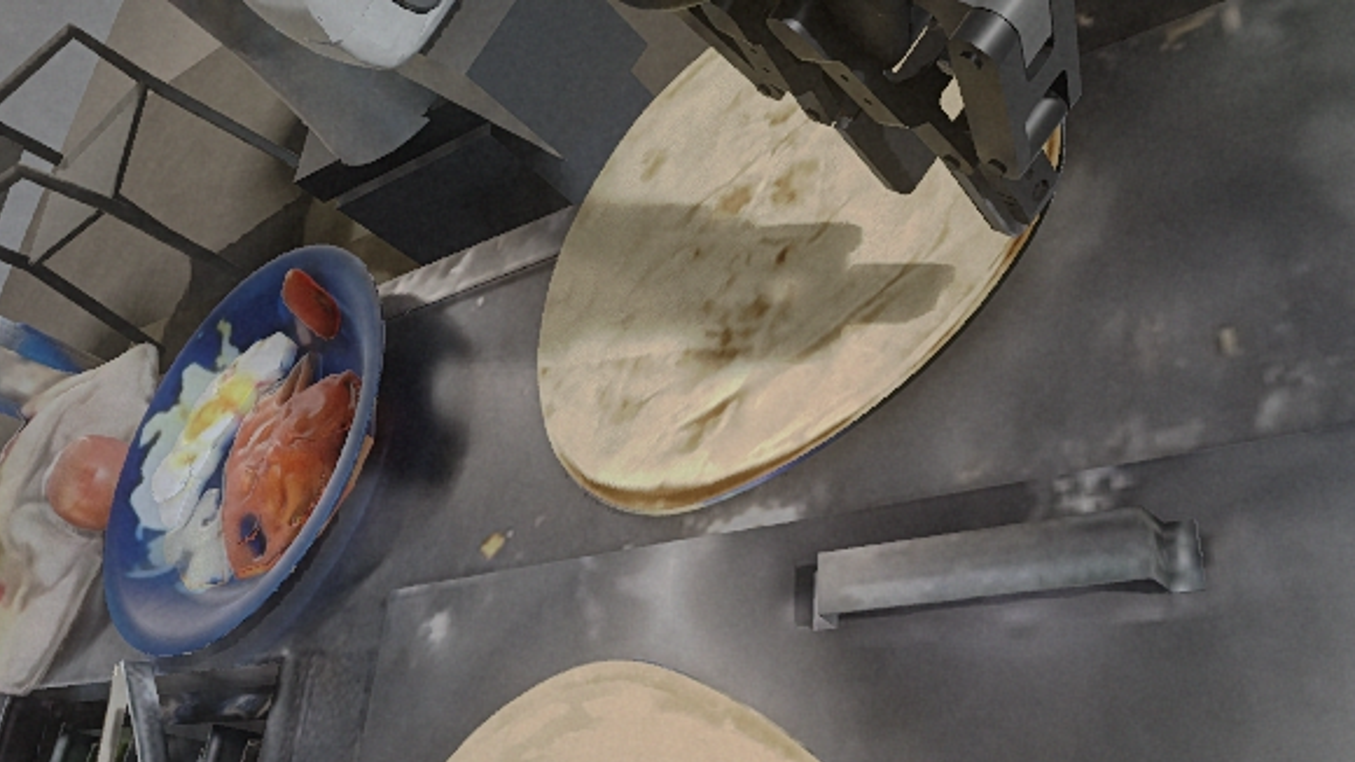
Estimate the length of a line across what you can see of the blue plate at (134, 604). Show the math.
True size: about 23.6 cm
Opposite edges: (144, 652), (345, 250)
Size in pixels = sqrt((345 - 144)^2 + (652 - 250)^2) = 449 px
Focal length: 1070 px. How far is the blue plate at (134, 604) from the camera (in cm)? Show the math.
Depth = focal length * true size / size in pixels = 1070 * 23.6 / 449 = 56.2 cm
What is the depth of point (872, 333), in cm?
38.2
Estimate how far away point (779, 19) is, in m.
0.24
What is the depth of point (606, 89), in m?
0.19
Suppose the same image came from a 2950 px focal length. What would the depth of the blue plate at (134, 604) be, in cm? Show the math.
Depth = focal length * true size / size in pixels = 2950 * 23.6 / 449 = 155.1 cm
